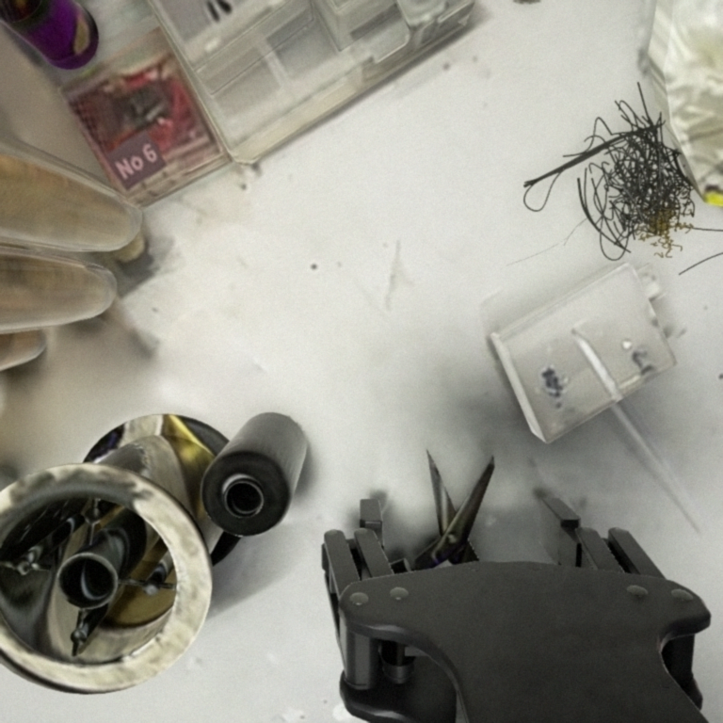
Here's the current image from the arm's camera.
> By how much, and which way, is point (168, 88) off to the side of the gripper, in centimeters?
10.7 cm left
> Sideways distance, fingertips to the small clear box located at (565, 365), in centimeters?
4.1 cm right
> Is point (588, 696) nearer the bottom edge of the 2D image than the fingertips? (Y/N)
Y
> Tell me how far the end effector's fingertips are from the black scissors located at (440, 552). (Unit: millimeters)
~30 mm
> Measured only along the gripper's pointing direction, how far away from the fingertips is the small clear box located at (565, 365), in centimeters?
~0.8 cm
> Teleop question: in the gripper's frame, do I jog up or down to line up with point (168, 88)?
up
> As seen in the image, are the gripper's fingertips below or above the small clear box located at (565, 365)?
below
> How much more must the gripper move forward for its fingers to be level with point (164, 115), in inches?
~0.4 in
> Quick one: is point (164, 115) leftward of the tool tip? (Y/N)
Y
